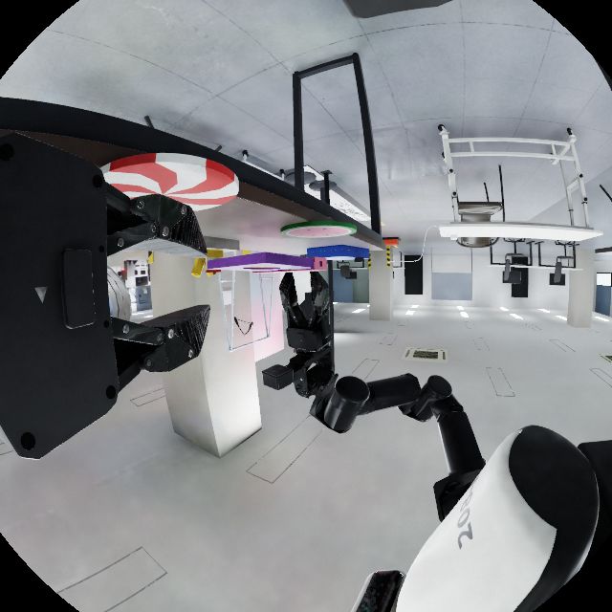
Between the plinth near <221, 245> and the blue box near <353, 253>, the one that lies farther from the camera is the blue box.
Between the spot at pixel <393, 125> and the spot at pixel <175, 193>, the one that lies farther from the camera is the spot at pixel <393, 125>.
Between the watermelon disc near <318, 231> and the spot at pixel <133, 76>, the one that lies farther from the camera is the spot at pixel <133, 76>.
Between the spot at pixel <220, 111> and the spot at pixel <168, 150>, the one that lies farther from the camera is the spot at pixel <220, 111>.
